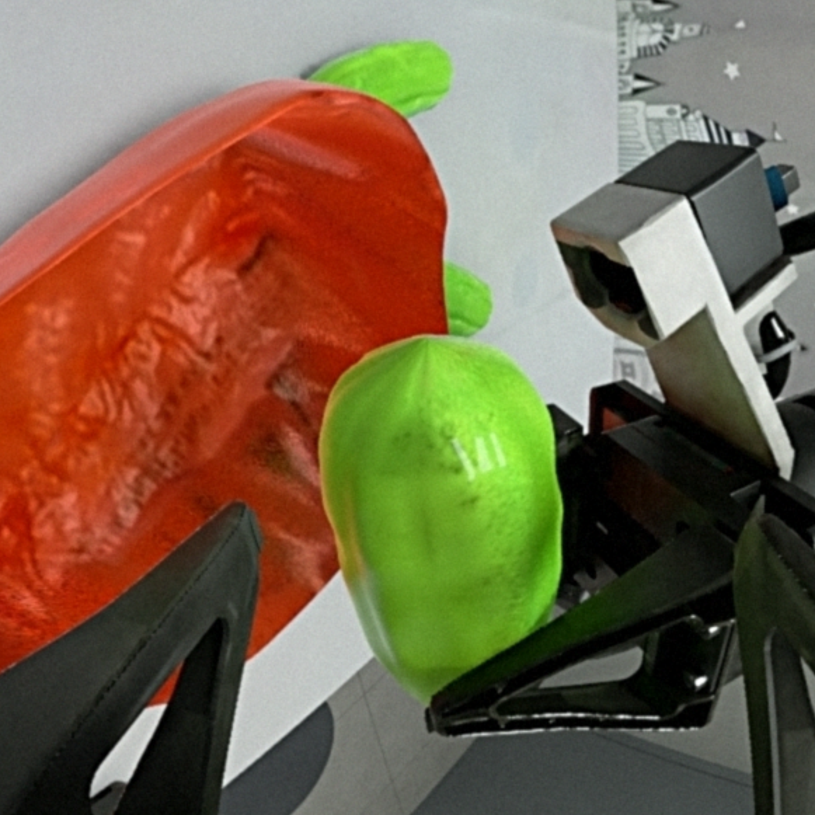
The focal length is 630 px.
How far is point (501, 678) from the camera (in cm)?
12.1
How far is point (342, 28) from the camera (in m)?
0.328
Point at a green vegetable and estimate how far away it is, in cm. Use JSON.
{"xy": [422, 429], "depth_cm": 10.1}
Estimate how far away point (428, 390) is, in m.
0.105
